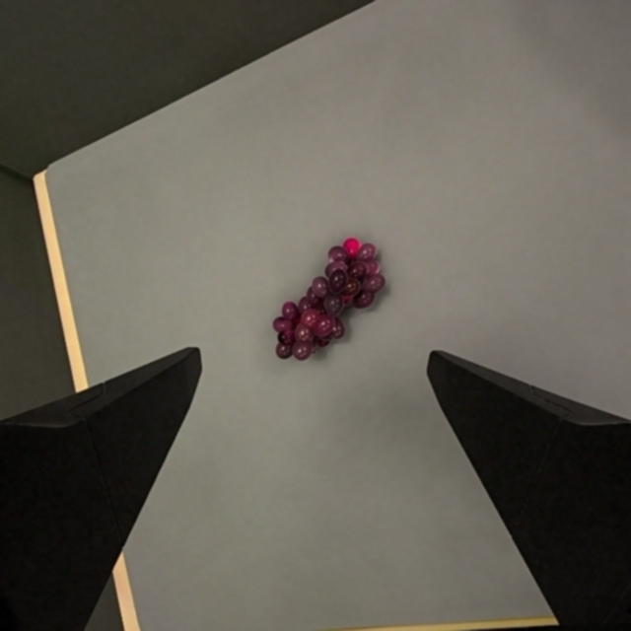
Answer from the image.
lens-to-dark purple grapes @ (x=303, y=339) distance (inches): 10.4
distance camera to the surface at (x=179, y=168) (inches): 13.8
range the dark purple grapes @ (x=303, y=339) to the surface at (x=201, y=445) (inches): 7.2
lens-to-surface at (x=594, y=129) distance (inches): 10.1
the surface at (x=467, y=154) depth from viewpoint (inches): 11.0
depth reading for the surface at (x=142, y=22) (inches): 32.3
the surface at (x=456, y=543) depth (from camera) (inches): 10.5
